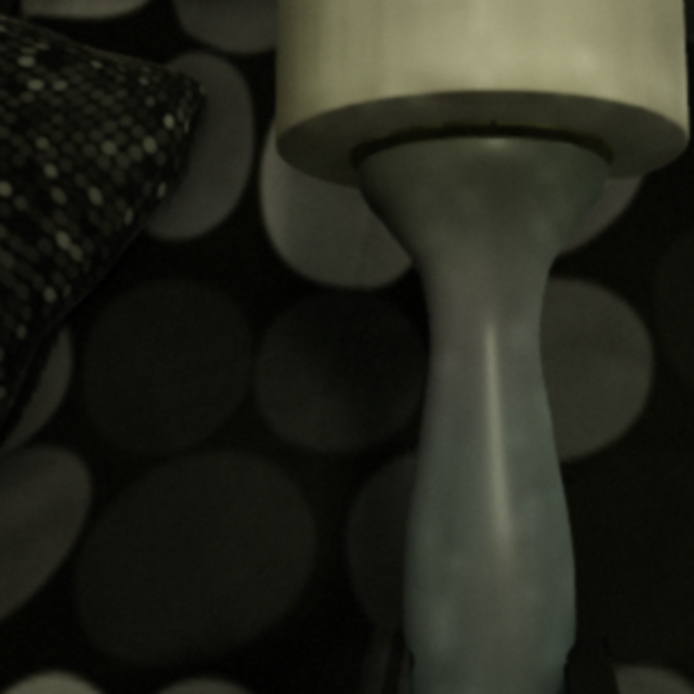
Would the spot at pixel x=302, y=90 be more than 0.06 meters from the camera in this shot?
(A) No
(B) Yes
(B)
